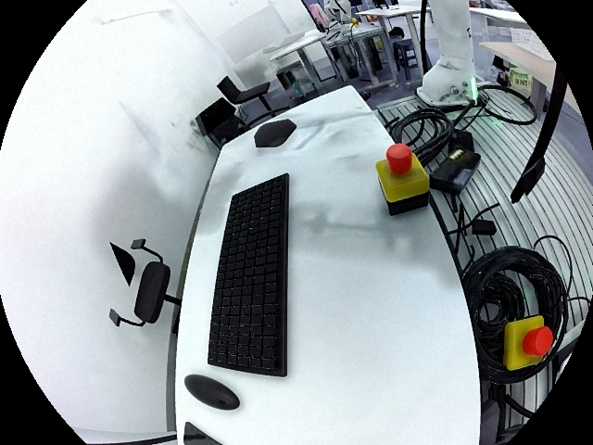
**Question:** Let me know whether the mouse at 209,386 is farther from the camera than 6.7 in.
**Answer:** Yes.

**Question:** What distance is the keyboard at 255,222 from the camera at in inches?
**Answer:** 18.0

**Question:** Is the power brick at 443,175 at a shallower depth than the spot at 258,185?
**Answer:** Yes.

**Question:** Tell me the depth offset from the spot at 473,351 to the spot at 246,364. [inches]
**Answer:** 4.8

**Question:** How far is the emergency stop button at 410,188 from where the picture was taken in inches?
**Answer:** 10.8

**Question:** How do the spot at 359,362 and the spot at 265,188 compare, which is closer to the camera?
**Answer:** spot at 359,362

